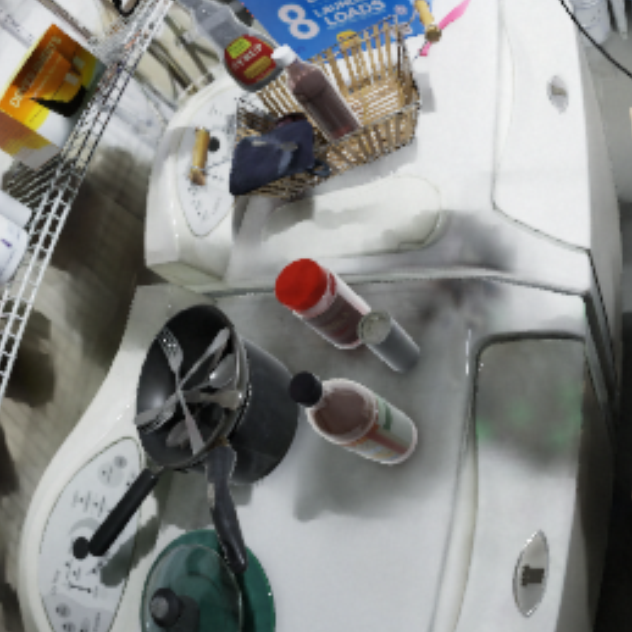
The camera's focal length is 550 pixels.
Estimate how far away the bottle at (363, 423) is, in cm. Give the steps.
True size: about 6.1 cm
Edge pixels: (346, 448), (382, 397)
Size in the image = sqrt((382 - 346)^2 + (448 - 397)^2) = 62 px
Depth = focal length * true size / size in the image = 550 * 6.1 / 62 = 54.1 cm
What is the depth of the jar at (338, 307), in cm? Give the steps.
True size: about 6.5 cm
Edge pixels: (319, 334), (352, 290)
Size in the image = sqrt((352 - 319)^2 + (334 - 290)^2) = 55 px
Depth = focal length * true size / size in the image = 550 * 6.5 / 55 = 65.0 cm
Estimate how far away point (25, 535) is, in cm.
67.2
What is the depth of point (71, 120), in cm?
75.9
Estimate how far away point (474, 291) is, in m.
0.644
